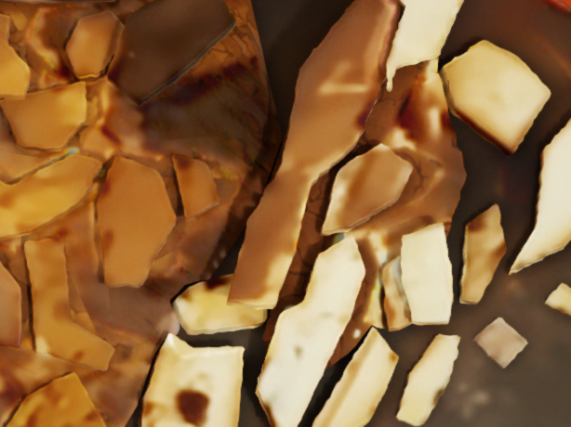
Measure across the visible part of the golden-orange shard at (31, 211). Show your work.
Actual span ≈ 2.6 cm
Edge pixels: (23, 179), (37, 231)
Span in the image = √((37 − 23)² + (231 − 179)²) = 54 px
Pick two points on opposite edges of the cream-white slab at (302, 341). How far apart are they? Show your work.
Actual span ≈ 9.8 cm
Edge pixels: (266, 416), (354, 235)
Span in the image = √((354 − 266)² + (416 − 235)²) = 201 px
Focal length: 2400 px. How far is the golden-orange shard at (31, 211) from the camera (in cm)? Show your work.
Distance = focal length × actual span ÷ span in the image = 2400 × 2.6 ÷ 54 = 115.6 cm
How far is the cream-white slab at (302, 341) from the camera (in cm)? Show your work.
Distance = focal length × actual span ÷ span in the image = 2400 × 9.8 ÷ 201 = 117.0 cm
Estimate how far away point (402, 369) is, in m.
1.176
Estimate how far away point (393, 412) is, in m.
1.168
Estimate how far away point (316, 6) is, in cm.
123.6
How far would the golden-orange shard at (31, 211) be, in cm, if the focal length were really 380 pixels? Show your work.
Distance = focal length × actual span ÷ span in the image = 380 × 2.6 ÷ 54 = 18.3 cm
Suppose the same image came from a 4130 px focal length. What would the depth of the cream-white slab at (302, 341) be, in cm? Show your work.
Distance = focal length × actual span ÷ span in the image = 4130 × 9.8 ÷ 201 = 201.4 cm
